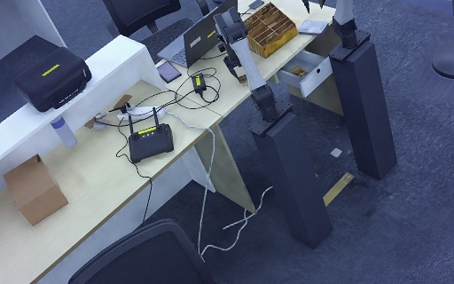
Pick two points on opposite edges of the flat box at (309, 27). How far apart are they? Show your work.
True size ≈ 12.7 cm
Opposite edges: (299, 27), (326, 29)
Size in the image = √((326 − 299)² + (29 − 27)²) = 27 px
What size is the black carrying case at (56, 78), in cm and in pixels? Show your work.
True size ≈ 29.0 cm
Opposite edges: (26, 100), (84, 60)
Size in the image = √((84 − 26)² + (100 − 60)²) = 70 px
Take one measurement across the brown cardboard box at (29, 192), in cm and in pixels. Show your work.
True size ≈ 19.4 cm
Opposite edges: (15, 202), (54, 177)
Size in the image = √((54 − 15)² + (202 − 177)²) = 46 px
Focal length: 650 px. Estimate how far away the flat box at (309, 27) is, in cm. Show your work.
Depth = focal length × true size ÷ size in the image = 650 × 12.7 ÷ 27 = 305.7 cm
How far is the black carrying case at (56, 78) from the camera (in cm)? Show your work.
Depth = focal length × true size ÷ size in the image = 650 × 29.0 ÷ 70 = 269.3 cm
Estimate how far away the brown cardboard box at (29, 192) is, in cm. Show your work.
Depth = focal length × true size ÷ size in the image = 650 × 19.4 ÷ 46 = 274.1 cm
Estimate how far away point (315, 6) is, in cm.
312.8
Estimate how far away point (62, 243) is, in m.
2.504
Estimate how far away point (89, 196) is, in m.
2.652
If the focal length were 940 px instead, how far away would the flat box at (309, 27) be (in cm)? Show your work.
Depth = focal length × true size ÷ size in the image = 940 × 12.7 ÷ 27 = 442.1 cm
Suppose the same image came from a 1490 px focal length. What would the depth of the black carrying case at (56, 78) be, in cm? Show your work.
Depth = focal length × true size ÷ size in the image = 1490 × 29.0 ÷ 70 = 617.3 cm
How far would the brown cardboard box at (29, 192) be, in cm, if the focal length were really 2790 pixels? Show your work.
Depth = focal length × true size ÷ size in the image = 2790 × 19.4 ÷ 46 = 1176.7 cm
